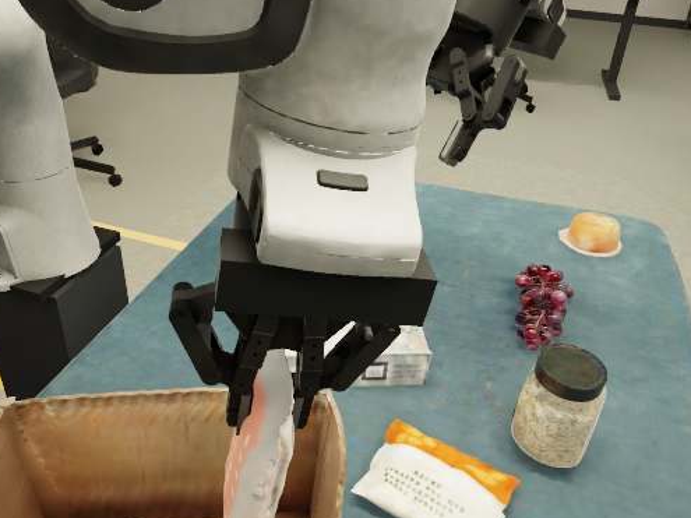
1. Out of the dark red grapes near (x=538, y=309) and the white orange packet near (x=416, y=485), which is closer in?
A) the white orange packet
B) the dark red grapes
A
2. Tell me which of the jar near (x=536, y=415) and the point at (x=4, y=467) sits nearer to the lens.
A) the point at (x=4, y=467)
B) the jar near (x=536, y=415)
A
3. As seen in the photo, which lies farther from the camera: the point at (x=384, y=379) or the point at (x=81, y=207)?
A) the point at (x=81, y=207)
B) the point at (x=384, y=379)
A
4. Which is at a greater distance from the camera, the point at (x=16, y=105) or the point at (x=45, y=408)?
A) the point at (x=16, y=105)
B) the point at (x=45, y=408)
A
5. What's the distance to the point at (x=205, y=20) from the camera position?
A) 17.7in
B) 8.5in
B
6. how far away is the dark red grapes near (x=538, y=309) from the white orange packet near (x=416, y=485)
A) 7.8in
B) 13.1in
B
7. Distance of the point at (x=409, y=440) from the lens?
A) 15.7in
B) 24.2in
C) 6.6in
D) 10.2in
B
8. Tell me how far it is between the point at (x=45, y=408) and the point at (x=384, y=379).
A) 29.2in
B) 14.2in
C) 6.9in
B
